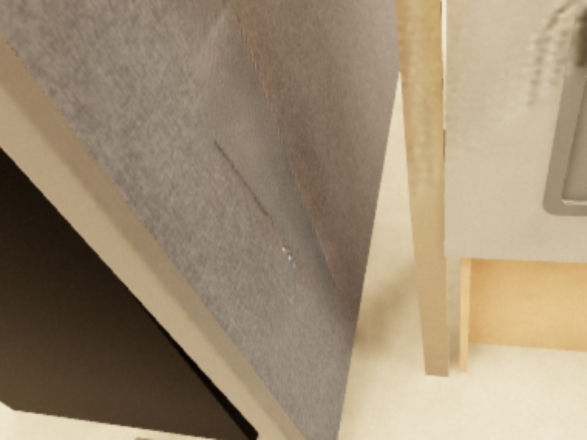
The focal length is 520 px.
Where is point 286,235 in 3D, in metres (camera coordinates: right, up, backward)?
(-0.006, -0.015, -0.494)

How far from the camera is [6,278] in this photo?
44.0 centimetres

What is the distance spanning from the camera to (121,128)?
28.3cm

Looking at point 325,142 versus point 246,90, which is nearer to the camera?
point 246,90

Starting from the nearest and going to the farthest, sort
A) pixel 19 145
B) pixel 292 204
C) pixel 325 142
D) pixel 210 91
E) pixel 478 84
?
pixel 19 145, pixel 478 84, pixel 210 91, pixel 292 204, pixel 325 142

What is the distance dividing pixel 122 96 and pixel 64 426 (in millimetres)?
614

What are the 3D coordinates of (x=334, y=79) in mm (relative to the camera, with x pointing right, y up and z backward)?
(52, 178, -656)

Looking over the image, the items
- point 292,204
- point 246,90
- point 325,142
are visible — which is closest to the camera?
point 246,90

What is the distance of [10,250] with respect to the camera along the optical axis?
402mm

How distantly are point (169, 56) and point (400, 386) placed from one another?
507mm

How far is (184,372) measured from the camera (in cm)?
51.5

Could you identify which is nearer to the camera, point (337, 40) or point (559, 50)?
point (559, 50)

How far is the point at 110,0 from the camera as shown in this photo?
0.909ft

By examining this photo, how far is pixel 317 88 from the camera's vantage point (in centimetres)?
59.2

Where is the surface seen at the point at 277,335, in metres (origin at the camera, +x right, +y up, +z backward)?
(-0.014, -0.104, -0.468)

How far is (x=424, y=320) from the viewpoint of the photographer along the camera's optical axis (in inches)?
22.20

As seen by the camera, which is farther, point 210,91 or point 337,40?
point 337,40

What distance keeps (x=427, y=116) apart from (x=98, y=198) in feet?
0.73

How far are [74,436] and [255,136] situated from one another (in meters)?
0.53

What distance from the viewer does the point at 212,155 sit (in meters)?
0.37

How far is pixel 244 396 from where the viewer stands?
420mm

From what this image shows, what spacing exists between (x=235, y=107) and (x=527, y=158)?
0.723 feet

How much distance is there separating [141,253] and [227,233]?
102 millimetres
